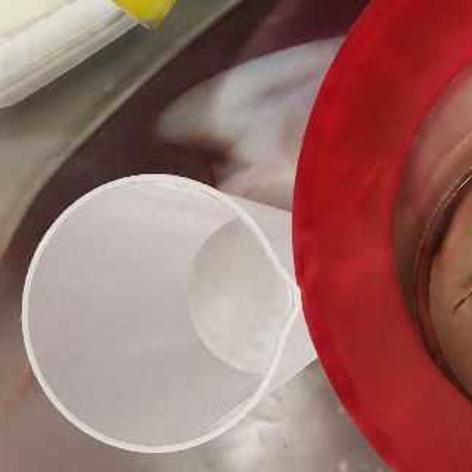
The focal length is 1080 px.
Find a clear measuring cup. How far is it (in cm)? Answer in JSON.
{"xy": [123, 354], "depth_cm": 38.8}
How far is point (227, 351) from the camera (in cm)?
45.5
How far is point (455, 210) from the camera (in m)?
0.425
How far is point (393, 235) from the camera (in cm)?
42.8
